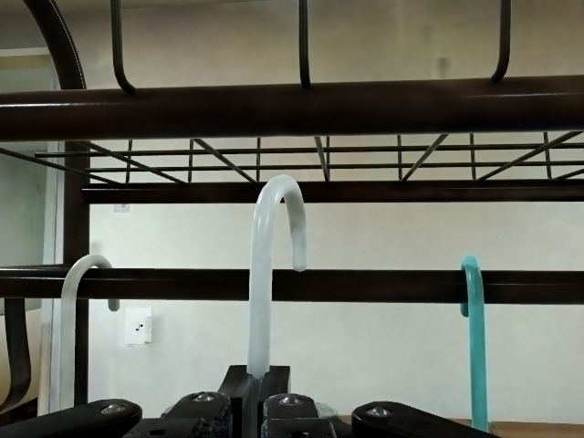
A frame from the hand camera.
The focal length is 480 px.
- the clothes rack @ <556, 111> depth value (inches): 5.4
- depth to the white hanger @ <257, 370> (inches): 5.4
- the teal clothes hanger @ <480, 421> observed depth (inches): 8.4
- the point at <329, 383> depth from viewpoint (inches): 75.9
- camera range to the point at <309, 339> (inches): 76.8
